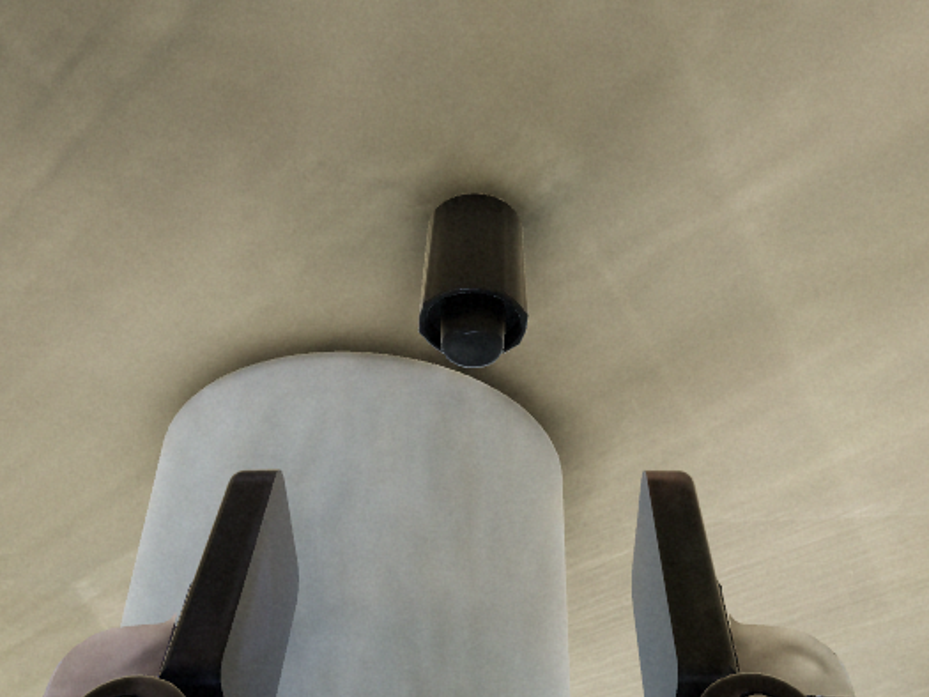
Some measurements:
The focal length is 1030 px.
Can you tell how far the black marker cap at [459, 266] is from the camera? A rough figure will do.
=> About 16 centimeters
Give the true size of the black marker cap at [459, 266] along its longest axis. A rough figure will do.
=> About 3 centimeters
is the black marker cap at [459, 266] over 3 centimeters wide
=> No
